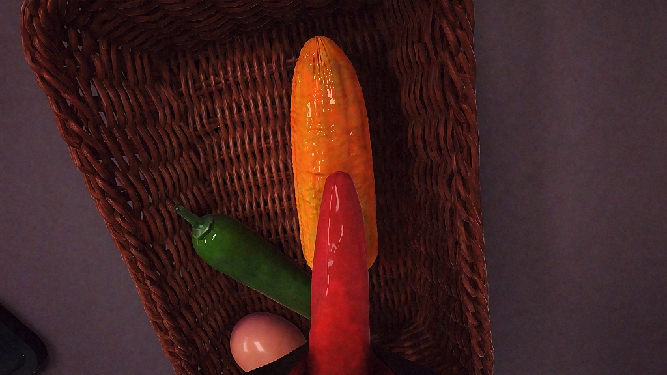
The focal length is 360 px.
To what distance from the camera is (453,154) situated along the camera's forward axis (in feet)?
0.603

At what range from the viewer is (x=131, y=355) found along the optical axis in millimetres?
301

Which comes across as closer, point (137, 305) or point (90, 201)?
point (90, 201)

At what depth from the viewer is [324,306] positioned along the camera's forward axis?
0.512ft

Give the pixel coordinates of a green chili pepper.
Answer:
(241,264)

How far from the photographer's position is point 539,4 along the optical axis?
0.210 meters

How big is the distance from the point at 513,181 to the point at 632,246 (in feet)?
0.353

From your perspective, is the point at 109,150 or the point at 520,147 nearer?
the point at 109,150

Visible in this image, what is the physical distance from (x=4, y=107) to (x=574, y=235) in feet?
1.301

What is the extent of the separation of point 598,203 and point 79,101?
0.321 m

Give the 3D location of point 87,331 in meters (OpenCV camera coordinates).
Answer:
(-0.200, 0.117, 0.293)

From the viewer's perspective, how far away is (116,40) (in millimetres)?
183

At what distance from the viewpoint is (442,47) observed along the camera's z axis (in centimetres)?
16.6

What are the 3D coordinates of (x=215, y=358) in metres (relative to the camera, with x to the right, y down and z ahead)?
(-0.080, 0.116, 0.245)

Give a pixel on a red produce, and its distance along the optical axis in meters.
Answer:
[333,318], 0.155 meters

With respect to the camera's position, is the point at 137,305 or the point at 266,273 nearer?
the point at 266,273

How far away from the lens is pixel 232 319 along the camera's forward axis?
0.261 metres

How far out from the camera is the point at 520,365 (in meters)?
0.303

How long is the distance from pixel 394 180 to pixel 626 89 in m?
0.156
